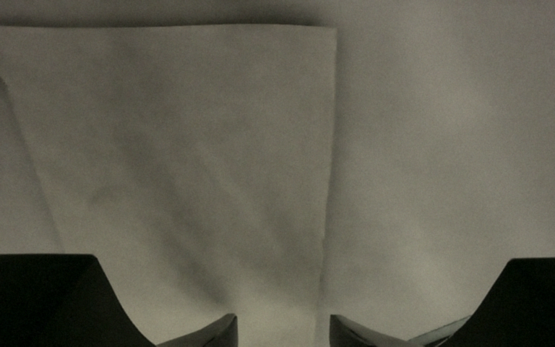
I'm trying to aim at the spot at pixel (170, 337) — tell me the sideways and up/down shift.
(A) 52 mm right, then 30 mm down
(B) 52 mm right, then 30 mm up
(C) 52 mm left, then 30 mm up
(D) 52 mm left, then 30 mm down
Answer:
(D)
What's the hand-relative offset to the spot at pixel (550, 238)?
(A) 102 mm left, then 28 mm down, then 9 mm forward
(B) 102 mm right, then 28 mm down, then 9 mm forward
(C) 102 mm right, then 28 mm up, then 9 mm forward
(D) 102 mm left, then 28 mm up, then 9 mm forward
Answer:
(C)
how much further forward from the jaw tips to the spot at pixel (431, 173)
Answer:
9 mm
